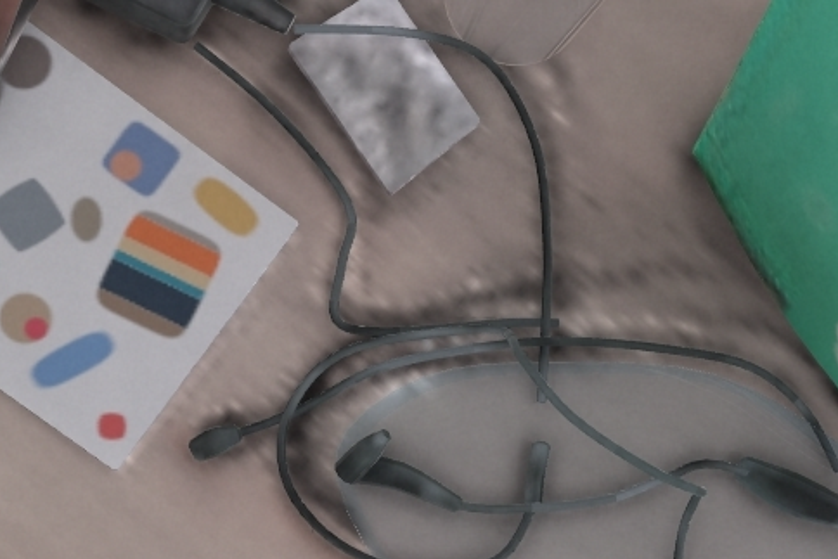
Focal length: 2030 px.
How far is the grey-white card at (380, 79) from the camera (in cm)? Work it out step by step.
Actual span ≈ 7.3 cm
Endpoints: (348, 34), (436, 160)
Span in pixels = √((436 − 348)² + (160 − 34)²) = 154 px
Distance from the camera = focal length × actual span ÷ span in pixels = 2030 × 7.3 ÷ 154 = 96.2 cm
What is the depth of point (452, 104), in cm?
95.8
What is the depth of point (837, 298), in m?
0.92
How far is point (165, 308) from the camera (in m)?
0.94
